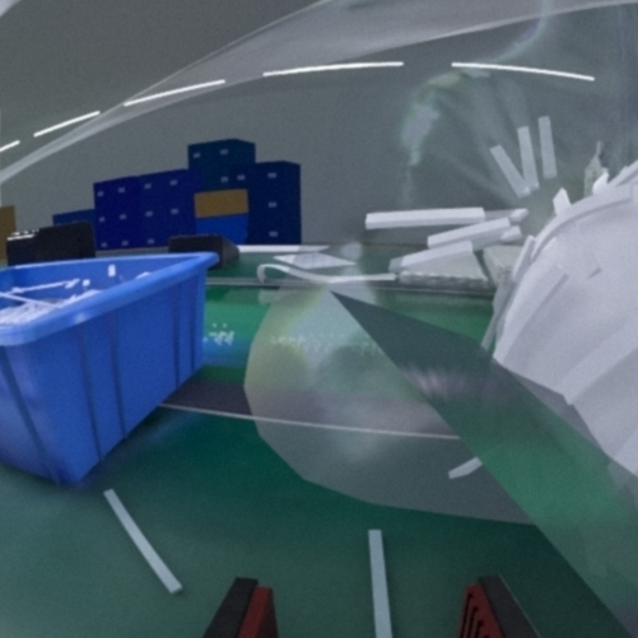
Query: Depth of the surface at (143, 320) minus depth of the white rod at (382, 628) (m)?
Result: 0.119 m farther.
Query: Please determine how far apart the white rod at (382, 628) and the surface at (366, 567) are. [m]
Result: About 0.027 m apart.
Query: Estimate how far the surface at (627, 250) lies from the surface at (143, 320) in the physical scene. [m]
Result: Roughly 0.216 m.
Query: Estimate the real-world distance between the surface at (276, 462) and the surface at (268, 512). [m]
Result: ~0.034 m
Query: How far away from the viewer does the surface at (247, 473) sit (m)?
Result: Somewhere near 0.177 m.
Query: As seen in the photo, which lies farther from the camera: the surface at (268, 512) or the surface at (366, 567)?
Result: The surface at (268, 512), I'd say.
